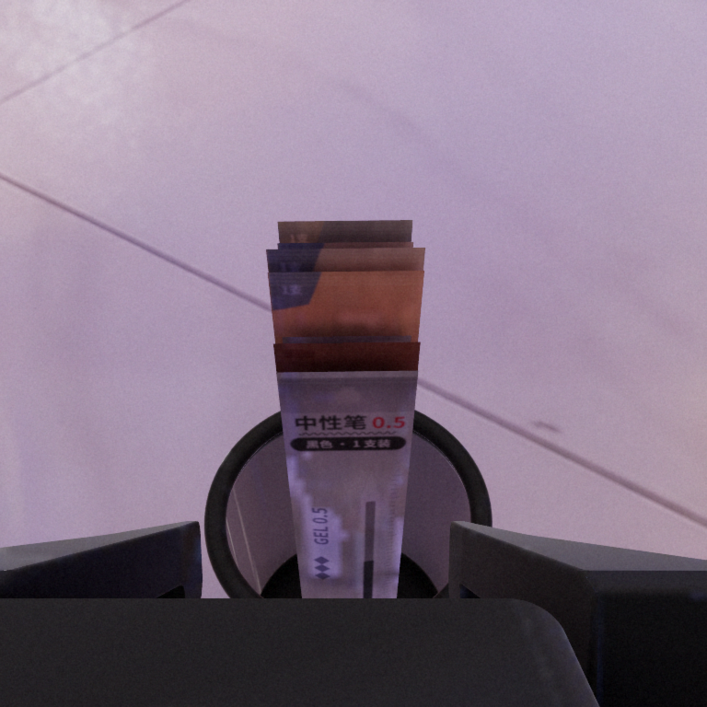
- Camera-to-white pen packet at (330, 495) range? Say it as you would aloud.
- Twenty-one centimetres.
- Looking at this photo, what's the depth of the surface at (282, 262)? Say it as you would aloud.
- Eighteen centimetres.
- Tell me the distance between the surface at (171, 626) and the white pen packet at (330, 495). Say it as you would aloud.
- Fourteen centimetres.
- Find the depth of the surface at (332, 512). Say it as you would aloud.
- Twenty-one centimetres.
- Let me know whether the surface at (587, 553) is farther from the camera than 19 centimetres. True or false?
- False.
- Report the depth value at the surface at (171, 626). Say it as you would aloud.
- Seven centimetres.
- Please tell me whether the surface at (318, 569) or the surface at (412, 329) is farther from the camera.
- The surface at (318, 569).
